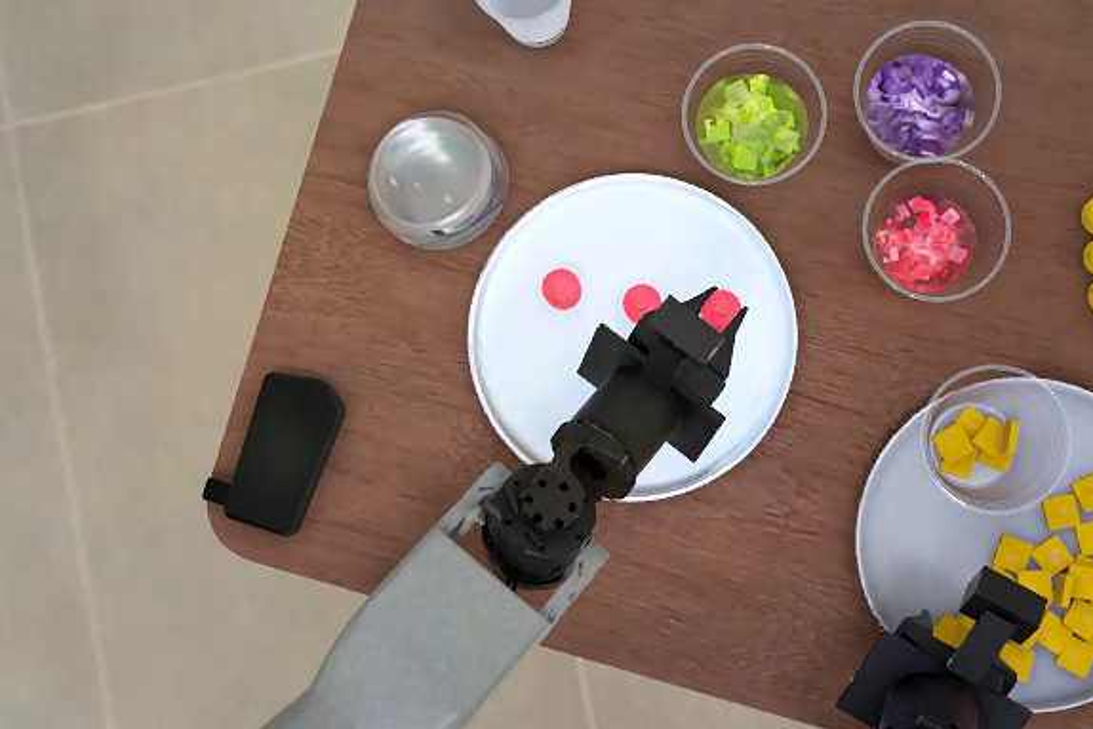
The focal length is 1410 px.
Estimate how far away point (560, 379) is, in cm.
103.3
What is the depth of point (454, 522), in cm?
85.6
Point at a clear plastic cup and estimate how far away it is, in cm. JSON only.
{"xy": [1052, 423], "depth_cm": 94.1}
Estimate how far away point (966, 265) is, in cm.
99.5
